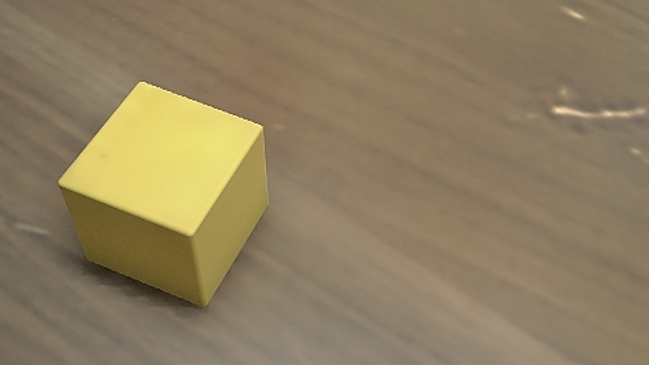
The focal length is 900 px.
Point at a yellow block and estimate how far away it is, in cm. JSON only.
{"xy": [156, 193], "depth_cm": 14.4}
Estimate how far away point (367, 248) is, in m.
0.17
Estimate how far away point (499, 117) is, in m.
0.19
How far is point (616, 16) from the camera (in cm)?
21.8
